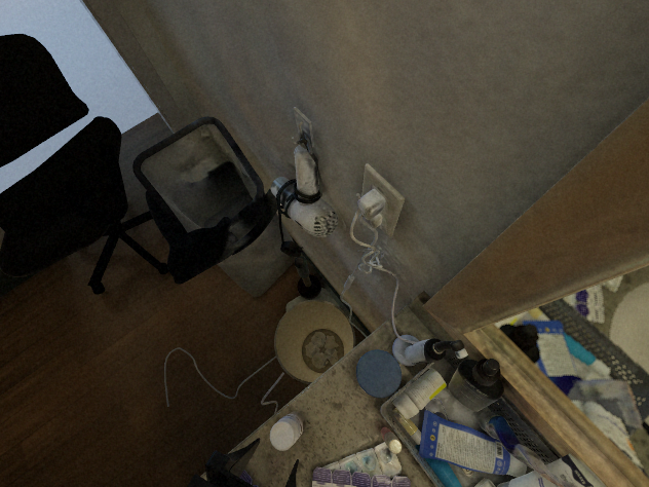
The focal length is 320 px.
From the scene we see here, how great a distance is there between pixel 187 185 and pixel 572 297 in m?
1.162

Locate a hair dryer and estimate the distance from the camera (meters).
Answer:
(306, 195), 0.620 meters

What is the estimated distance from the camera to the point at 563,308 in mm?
286

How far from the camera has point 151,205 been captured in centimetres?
95.0

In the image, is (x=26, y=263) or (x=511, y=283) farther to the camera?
(x=26, y=263)

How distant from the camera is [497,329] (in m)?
0.405

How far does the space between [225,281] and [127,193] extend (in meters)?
0.830

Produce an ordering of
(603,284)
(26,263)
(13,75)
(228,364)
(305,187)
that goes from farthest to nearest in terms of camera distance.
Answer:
(228,364) → (26,263) → (13,75) → (305,187) → (603,284)

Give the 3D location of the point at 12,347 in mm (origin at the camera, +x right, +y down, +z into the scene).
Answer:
(-1510, 504, 1510)

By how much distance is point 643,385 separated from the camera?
0.874 feet

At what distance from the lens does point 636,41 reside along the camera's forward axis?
146 millimetres

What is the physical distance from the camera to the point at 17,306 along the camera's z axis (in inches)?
62.59

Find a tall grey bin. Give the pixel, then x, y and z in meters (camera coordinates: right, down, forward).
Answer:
(201, 176), at (-0.452, -0.246, 1.167)

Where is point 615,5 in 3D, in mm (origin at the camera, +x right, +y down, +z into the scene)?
(125, -102, 144)

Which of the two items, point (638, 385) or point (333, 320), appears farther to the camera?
point (333, 320)

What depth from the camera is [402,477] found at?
1.628 ft

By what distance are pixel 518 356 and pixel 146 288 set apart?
5.374ft

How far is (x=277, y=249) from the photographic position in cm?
129.7

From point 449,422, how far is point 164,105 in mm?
1431
